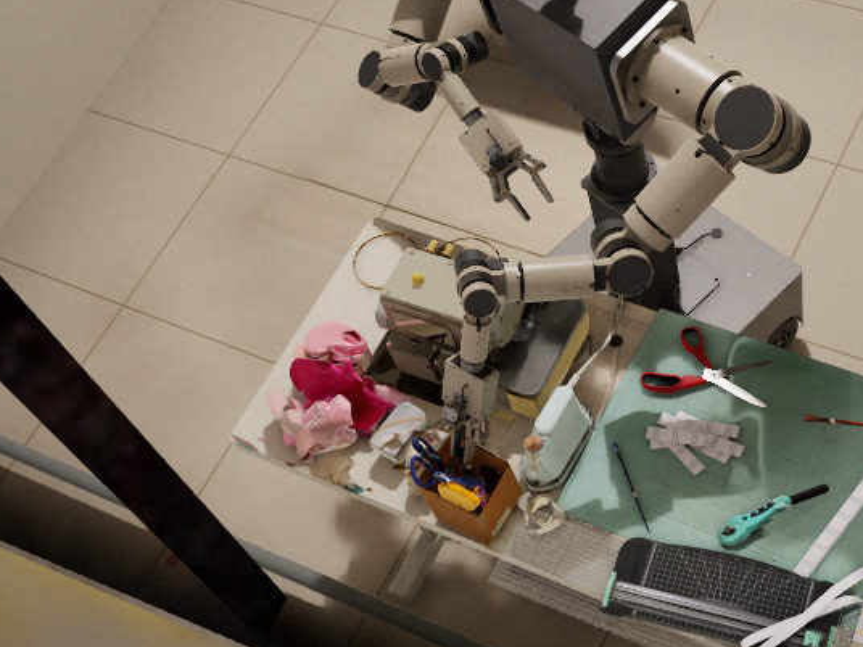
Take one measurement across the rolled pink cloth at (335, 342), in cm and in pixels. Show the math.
Physical span ~ 12.6 cm
Edge pixels: (309, 332), (371, 356)
Span in pixels = sqrt((371 - 309)**2 + (356 - 332)**2) = 66 px
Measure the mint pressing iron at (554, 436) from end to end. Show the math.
Physical span ~ 16.5 cm
Edge pixels: (530, 480), (576, 398)
Span in pixels = sqrt((576 - 530)**2 + (480 - 398)**2) = 94 px
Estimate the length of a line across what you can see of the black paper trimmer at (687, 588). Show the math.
Physical span ~ 31.8 cm
Edge pixels: (612, 572), (799, 614)
Span in pixels = sqrt((799 - 612)**2 + (614 - 572)**2) = 192 px
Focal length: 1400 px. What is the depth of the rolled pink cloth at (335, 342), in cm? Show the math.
Depth = focal length * physical span / span in pixels = 1400 * 12.6 / 66 = 267.3 cm
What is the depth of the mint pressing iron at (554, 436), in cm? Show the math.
Depth = focal length * physical span / span in pixels = 1400 * 16.5 / 94 = 245.7 cm
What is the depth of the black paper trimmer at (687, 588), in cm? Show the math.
Depth = focal length * physical span / span in pixels = 1400 * 31.8 / 192 = 231.9 cm
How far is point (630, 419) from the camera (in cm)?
250.7
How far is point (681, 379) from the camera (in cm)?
250.7
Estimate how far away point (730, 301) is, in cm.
317.7
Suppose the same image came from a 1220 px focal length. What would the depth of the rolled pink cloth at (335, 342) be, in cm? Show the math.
Depth = focal length * physical span / span in pixels = 1220 * 12.6 / 66 = 232.9 cm
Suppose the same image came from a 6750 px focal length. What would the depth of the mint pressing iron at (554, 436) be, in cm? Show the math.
Depth = focal length * physical span / span in pixels = 6750 * 16.5 / 94 = 1184.8 cm
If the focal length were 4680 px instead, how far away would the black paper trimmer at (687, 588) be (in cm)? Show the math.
Depth = focal length * physical span / span in pixels = 4680 * 31.8 / 192 = 775.1 cm
